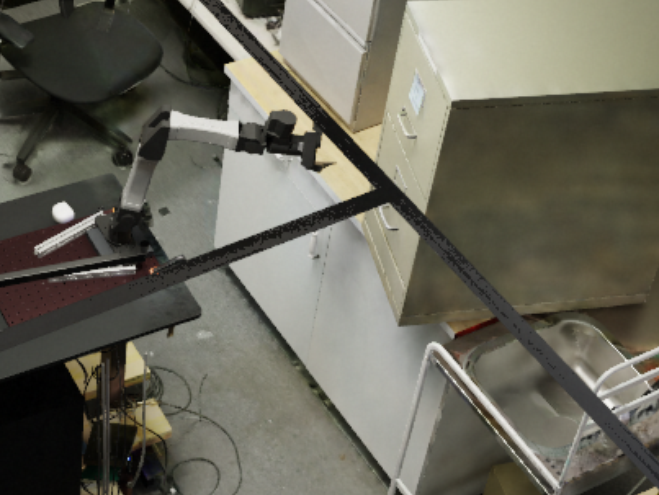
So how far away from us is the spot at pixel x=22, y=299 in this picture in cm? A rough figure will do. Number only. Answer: 425
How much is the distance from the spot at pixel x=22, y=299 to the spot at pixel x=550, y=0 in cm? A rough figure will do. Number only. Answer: 158
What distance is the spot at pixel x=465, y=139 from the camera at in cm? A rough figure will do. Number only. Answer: 377
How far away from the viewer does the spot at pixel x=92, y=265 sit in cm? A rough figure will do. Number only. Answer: 348
